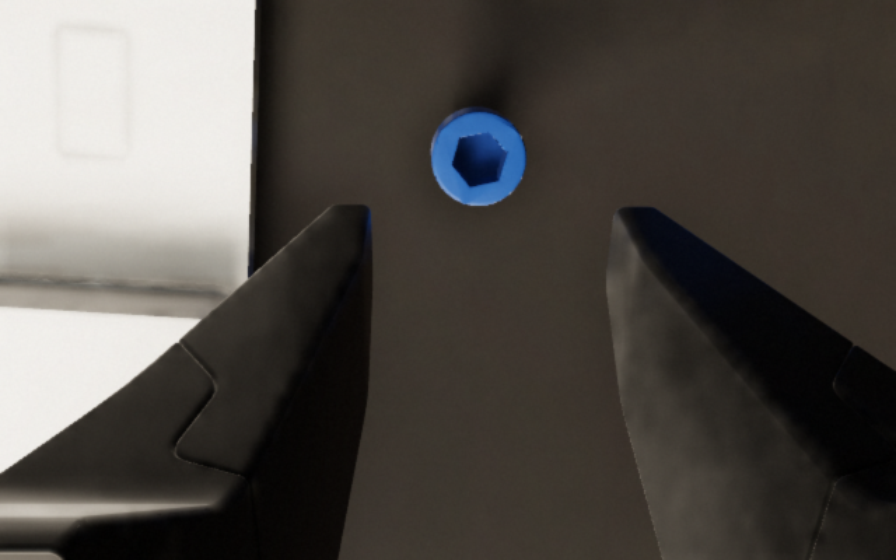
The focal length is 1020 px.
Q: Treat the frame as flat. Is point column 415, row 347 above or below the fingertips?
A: Point column 415, row 347 appears below the fingertips in the frame.
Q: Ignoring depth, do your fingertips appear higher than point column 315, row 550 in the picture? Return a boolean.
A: True.
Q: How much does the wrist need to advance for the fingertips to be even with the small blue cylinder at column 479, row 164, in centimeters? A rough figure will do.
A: Approx. 3 cm.
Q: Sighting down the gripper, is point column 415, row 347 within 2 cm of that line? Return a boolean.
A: False
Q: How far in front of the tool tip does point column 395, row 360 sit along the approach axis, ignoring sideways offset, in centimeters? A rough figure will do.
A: That'd be 4 cm.
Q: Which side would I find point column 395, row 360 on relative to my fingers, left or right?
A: I'm going with left.
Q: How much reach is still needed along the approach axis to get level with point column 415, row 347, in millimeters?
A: 41 mm ahead.
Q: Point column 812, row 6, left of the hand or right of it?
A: Right, as far as I can tell.
